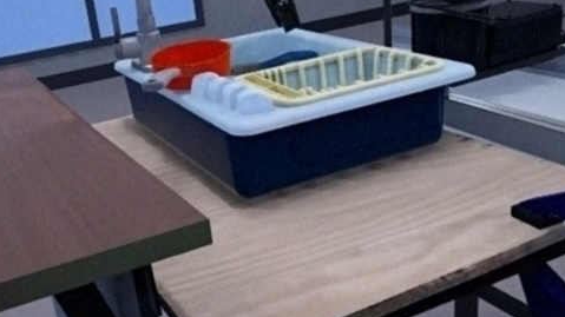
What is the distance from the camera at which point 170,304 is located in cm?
49.2

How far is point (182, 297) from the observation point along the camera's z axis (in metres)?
0.500

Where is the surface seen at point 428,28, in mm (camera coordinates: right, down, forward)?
(177, -158, 871)

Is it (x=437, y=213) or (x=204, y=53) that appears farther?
(x=204, y=53)

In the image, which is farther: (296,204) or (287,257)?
(296,204)

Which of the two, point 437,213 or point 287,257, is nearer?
point 287,257

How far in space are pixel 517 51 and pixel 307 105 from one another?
0.391 meters

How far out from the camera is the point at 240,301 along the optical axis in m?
0.490

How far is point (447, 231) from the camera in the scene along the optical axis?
56.5cm

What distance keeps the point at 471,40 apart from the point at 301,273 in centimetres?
46.7

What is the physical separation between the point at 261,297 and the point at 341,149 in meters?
0.219

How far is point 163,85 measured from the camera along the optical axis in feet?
2.127

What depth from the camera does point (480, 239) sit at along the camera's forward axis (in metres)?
0.548

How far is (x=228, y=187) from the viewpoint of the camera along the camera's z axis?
0.669 metres

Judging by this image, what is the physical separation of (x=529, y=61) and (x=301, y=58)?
0.937 ft

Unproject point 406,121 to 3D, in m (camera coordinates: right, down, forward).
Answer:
(0.121, -0.036, 0.698)

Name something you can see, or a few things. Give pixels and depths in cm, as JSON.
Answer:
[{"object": "yellow dish rack", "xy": [301, 98], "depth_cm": 63.7}, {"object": "orange pan", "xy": [175, 63], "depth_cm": 79.2}, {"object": "toy sink", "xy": [227, 132], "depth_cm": 62.2}]

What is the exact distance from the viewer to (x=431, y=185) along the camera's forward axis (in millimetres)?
652
